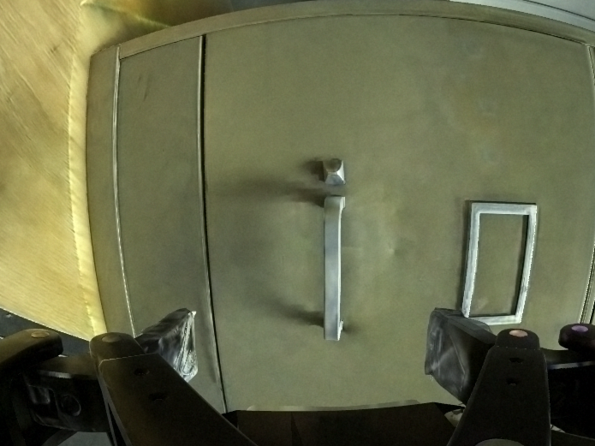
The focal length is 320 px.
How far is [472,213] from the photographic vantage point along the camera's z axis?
190 mm

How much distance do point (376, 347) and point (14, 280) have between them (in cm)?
27.4

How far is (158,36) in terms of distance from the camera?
21.7 centimetres

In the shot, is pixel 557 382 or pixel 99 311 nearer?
pixel 557 382

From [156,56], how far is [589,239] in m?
0.37

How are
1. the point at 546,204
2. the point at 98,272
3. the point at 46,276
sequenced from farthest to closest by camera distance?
the point at 98,272, the point at 46,276, the point at 546,204

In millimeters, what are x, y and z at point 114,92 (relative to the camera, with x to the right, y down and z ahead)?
(-156, -113, 229)

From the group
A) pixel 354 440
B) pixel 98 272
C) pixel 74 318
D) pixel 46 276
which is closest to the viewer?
pixel 354 440

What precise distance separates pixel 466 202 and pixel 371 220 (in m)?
0.07

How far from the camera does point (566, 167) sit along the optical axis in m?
0.17

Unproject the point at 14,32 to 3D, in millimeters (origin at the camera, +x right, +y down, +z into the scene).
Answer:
(-212, -146, 144)

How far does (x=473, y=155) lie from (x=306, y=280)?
0.466 ft

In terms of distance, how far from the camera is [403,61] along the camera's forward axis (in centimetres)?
18.6

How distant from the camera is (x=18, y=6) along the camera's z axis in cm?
13.9

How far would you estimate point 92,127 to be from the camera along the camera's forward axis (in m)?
0.24

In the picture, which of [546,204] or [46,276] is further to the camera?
[46,276]

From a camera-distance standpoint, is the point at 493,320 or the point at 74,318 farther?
the point at 74,318

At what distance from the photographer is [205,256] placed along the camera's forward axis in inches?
9.16

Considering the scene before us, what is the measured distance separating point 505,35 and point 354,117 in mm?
132

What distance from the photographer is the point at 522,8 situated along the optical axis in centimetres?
48.2

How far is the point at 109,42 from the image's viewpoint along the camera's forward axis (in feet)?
0.83

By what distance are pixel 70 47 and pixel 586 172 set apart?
43.3 cm

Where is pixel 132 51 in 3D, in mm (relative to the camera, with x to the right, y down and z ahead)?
(-140, -147, 223)
